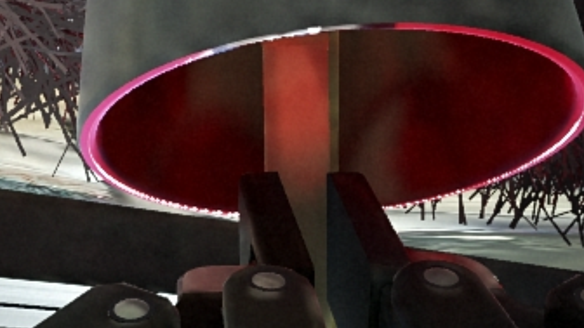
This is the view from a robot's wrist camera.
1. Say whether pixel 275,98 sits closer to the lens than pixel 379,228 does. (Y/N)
N
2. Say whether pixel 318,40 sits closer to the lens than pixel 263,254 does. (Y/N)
N
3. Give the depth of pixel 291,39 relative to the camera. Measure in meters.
0.176 meters
